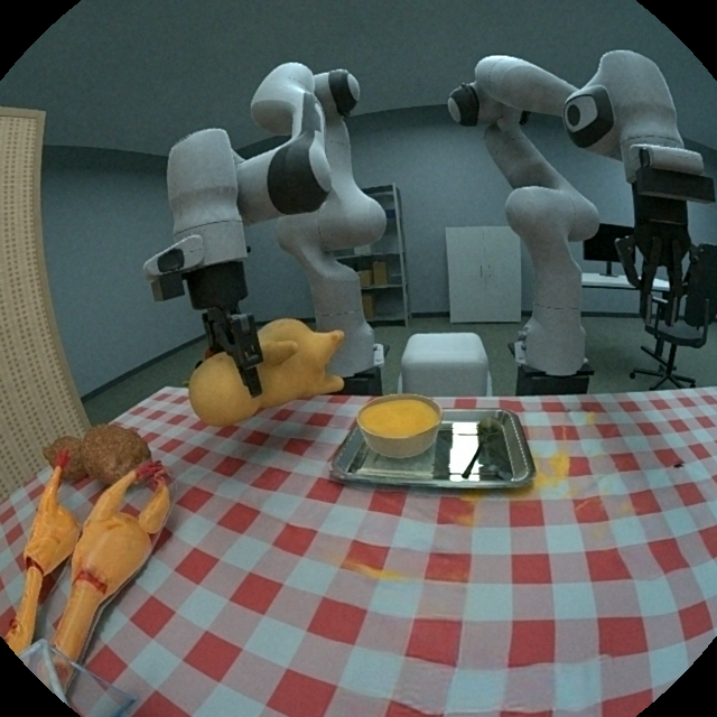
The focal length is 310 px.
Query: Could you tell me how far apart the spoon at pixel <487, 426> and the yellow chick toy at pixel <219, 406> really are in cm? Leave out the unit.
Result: 37.8
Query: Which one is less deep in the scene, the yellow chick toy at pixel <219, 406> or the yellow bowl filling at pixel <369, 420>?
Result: yellow chick toy
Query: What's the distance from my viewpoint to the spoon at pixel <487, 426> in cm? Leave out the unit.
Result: 44.2
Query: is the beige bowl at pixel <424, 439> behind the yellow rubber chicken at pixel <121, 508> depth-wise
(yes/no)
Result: Yes.
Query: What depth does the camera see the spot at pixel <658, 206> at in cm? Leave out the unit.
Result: 19.6
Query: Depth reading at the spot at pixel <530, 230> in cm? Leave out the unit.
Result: 48.5
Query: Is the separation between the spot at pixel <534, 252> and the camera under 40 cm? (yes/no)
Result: No.
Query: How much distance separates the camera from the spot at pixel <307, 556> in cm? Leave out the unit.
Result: 27.0
